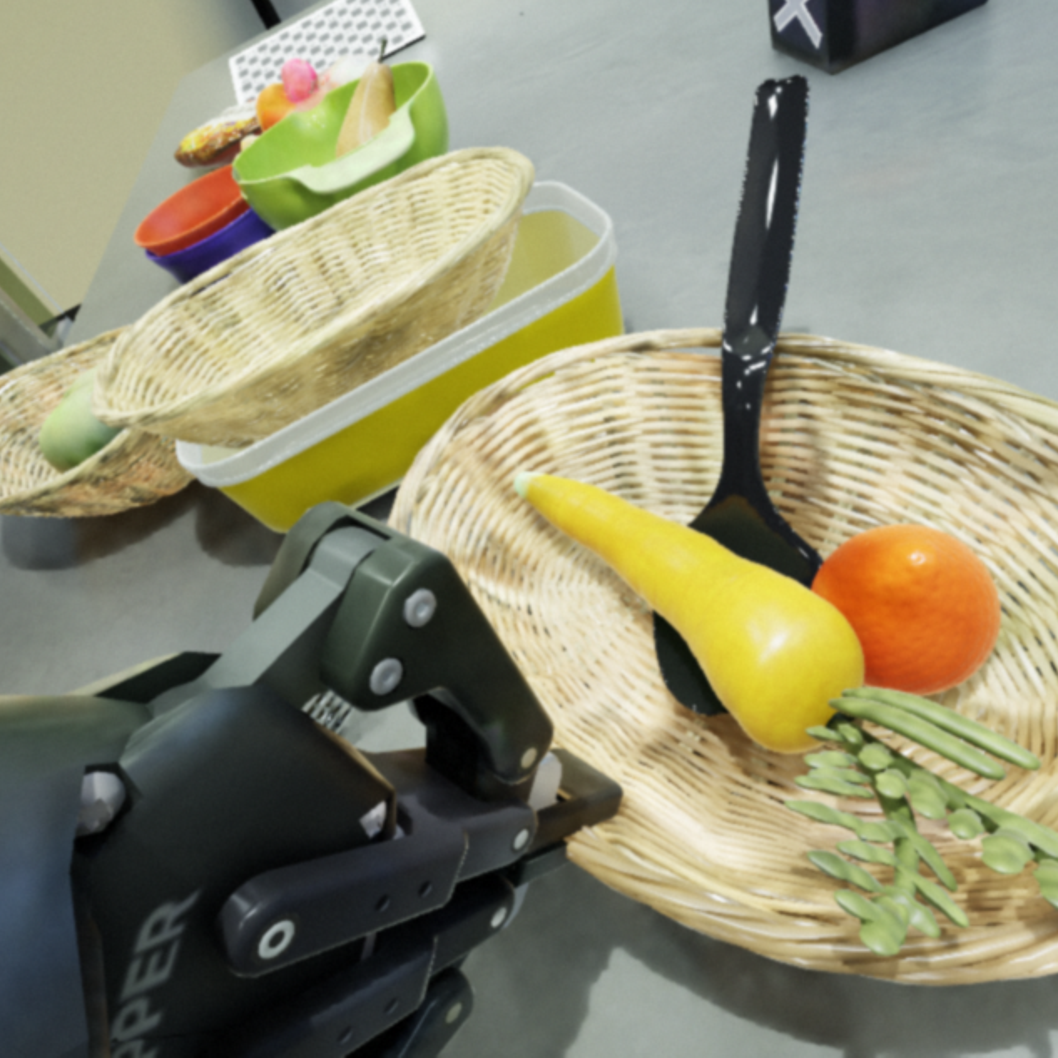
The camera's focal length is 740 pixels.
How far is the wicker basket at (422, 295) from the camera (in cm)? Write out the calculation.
Real size ≈ 20.4 cm
Edge pixels: (107, 426), (529, 191)
Size in the image = √((529 − 107)² + (426 − 191)²) = 483 px
Depth = focal length × real size / size in the image = 740 × 20.4 / 483 = 31.3 cm
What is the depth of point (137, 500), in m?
0.46
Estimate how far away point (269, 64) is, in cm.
116.0
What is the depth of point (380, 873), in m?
0.11
